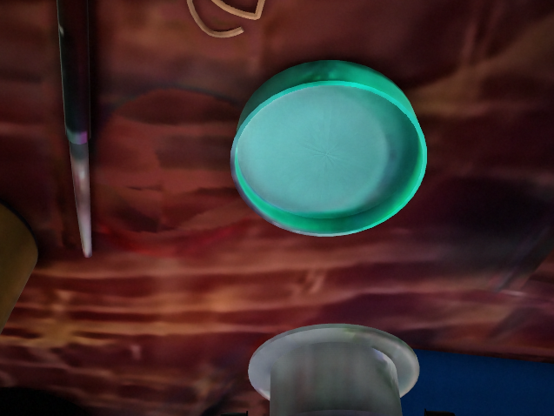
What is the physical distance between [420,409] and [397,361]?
10.4cm

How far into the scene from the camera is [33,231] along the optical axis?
22.2 centimetres

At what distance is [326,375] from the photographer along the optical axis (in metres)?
0.147

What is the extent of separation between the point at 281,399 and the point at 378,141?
0.293 feet

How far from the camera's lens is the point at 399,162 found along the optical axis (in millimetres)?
181

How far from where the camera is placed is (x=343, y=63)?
16.1 centimetres

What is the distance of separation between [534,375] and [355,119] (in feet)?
0.616

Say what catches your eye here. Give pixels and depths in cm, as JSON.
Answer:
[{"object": "long dark brush", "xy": [76, 81], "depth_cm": 16.3}, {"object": "rubber band", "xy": [224, 34], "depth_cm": 15.8}, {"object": "green lid", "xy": [295, 136], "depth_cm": 17.5}]

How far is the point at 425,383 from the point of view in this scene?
0.257 meters

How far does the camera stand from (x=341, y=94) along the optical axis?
0.536ft

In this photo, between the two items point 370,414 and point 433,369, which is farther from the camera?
point 433,369

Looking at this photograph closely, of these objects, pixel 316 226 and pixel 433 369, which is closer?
pixel 316 226

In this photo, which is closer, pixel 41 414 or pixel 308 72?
pixel 308 72

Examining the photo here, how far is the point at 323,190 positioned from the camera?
19.1 cm

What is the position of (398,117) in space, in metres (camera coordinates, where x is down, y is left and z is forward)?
(-0.030, -0.040, 0.168)

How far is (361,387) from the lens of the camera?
0.474ft

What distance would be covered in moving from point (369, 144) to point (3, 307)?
0.153m

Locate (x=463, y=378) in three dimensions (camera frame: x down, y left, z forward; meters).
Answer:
(0.087, -0.096, 0.262)
